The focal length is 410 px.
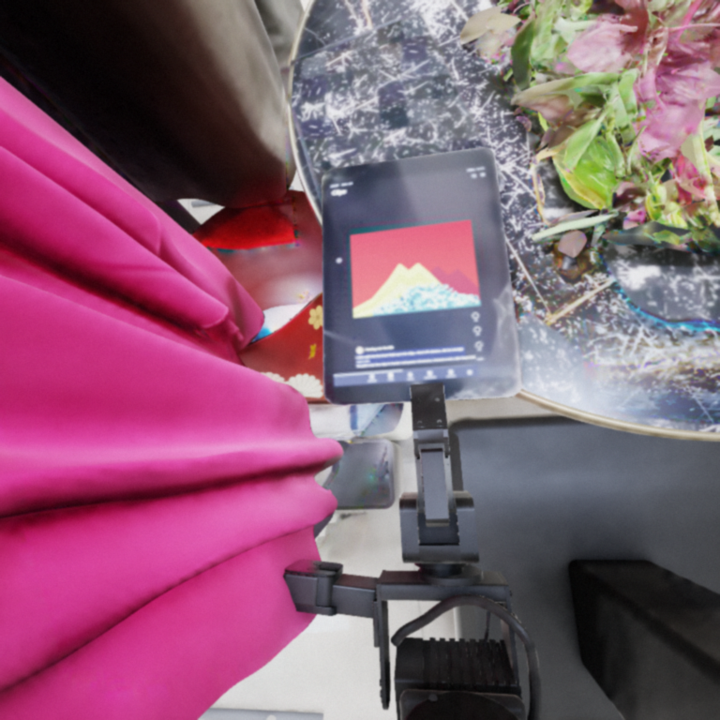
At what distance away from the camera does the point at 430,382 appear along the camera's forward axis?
13.94 inches

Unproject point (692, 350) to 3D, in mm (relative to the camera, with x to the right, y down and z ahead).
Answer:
(271, -8, 334)

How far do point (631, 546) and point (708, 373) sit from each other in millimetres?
593

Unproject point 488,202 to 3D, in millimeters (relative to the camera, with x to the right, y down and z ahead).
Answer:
(121, -148, 384)

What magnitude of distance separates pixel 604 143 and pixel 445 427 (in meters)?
0.283

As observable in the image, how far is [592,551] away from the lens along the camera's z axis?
0.770 metres

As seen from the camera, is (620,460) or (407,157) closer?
(407,157)

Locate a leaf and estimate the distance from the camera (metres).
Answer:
[693,217], 0.331 metres

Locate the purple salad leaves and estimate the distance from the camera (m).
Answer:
[704, 79], 0.324 m

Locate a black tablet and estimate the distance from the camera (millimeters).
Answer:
(404, 232), 392 millimeters

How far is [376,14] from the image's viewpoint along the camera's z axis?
1.549ft

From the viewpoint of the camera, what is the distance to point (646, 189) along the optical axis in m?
0.335

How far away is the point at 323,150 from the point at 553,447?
701 millimetres

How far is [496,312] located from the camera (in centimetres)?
35.9

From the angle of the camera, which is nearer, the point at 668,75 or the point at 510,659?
the point at 510,659

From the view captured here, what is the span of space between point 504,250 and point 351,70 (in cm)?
28.1

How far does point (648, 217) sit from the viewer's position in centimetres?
33.3

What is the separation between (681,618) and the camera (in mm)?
485

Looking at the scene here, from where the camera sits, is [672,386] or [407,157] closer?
[672,386]

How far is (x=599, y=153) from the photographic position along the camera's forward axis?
1.130 feet
